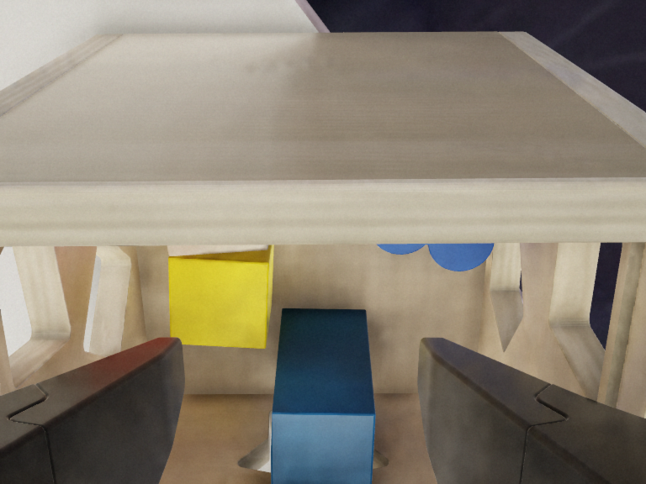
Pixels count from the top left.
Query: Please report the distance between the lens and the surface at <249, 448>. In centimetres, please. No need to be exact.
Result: Roughly 26 centimetres.
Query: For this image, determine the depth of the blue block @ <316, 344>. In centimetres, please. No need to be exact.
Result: Maybe 25 centimetres.
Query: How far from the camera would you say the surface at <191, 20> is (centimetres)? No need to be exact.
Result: 24 centimetres from the camera.
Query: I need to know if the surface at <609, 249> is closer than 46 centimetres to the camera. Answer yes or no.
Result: no
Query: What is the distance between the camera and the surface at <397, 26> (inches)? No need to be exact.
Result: Around 38 inches.
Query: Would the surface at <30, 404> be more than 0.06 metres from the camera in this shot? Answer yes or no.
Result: yes
